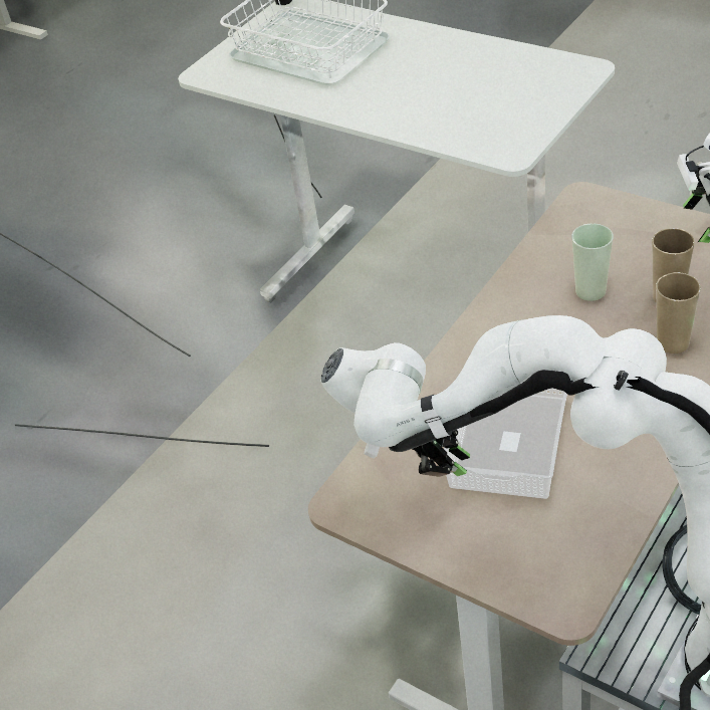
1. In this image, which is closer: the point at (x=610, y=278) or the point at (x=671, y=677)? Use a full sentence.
Of the point at (x=671, y=677) and the point at (x=610, y=278), the one nearer the lens is the point at (x=671, y=677).
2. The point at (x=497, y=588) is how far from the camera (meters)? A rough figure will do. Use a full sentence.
Measured from the camera, the point at (x=497, y=588) is 2.0 meters away.
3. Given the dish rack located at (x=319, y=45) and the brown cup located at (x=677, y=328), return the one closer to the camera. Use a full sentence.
Comparing the dish rack located at (x=319, y=45) and the brown cup located at (x=677, y=328), the smaller distance from the camera belongs to the brown cup.
